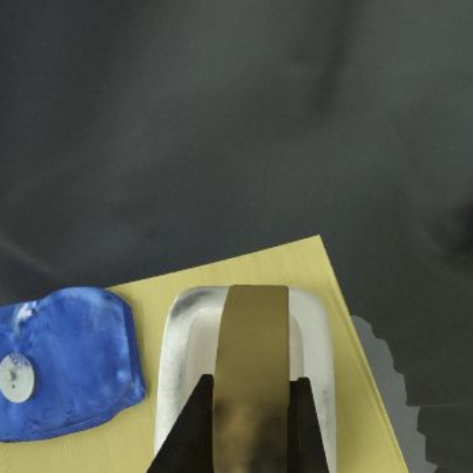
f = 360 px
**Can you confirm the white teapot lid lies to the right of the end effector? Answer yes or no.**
No

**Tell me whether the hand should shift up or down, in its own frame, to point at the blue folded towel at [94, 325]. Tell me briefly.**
The gripper should go down.

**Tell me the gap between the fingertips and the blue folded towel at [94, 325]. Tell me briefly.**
326 millimetres.

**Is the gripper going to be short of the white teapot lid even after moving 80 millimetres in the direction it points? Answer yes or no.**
Yes

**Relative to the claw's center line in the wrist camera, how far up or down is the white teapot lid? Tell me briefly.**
Jog 158 millimetres down.

